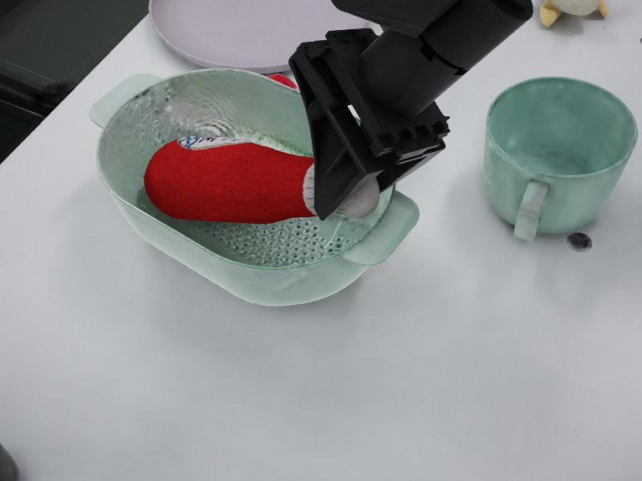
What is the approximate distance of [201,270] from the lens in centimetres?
60.5

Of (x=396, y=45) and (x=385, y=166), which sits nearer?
(x=396, y=45)

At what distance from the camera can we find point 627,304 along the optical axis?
0.62 m

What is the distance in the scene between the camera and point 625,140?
25.55 inches

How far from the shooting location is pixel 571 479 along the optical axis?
0.54 m

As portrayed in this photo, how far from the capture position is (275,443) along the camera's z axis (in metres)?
0.57

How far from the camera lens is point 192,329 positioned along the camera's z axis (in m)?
0.63

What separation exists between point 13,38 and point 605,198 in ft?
4.53

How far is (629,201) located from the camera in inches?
27.12

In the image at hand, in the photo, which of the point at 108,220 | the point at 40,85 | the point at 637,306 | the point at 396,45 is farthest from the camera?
the point at 40,85

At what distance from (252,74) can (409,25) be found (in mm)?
277

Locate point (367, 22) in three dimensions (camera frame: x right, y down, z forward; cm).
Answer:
(5.4, -25.1, 87.8)

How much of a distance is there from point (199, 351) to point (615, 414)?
325mm

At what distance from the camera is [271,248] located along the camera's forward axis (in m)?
0.68

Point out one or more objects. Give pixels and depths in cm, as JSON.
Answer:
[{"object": "green cup", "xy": [579, 129], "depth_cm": 70.0}, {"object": "red sauce bottle", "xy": [238, 195], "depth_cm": 60.1}]

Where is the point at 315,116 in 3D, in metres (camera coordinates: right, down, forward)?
(-0.004, -0.087, 0.530)

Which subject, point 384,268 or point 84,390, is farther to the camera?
point 384,268

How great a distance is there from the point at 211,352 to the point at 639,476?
1.088 ft
